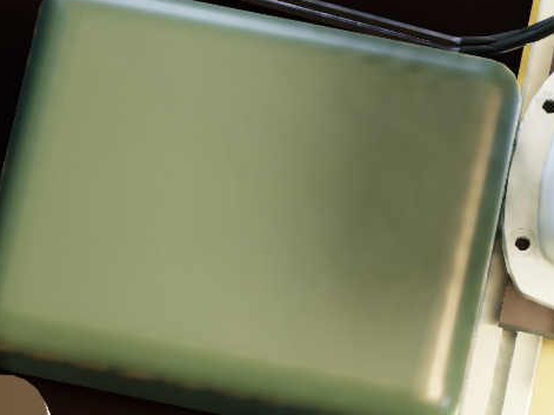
Not the pixel distance, the real one: how far is the green box located at (282, 249) from the spot at (28, 223) in cm? A rough figure will do. Number only. 14
How far away does the green box located at (282, 249) sit from the point where this was shot in cm? A rough figure will do. Number only. 209
Work out how far the spot at (393, 209) is from the camera's viewpoint. (in cm) A rough figure will do. Number only. 209
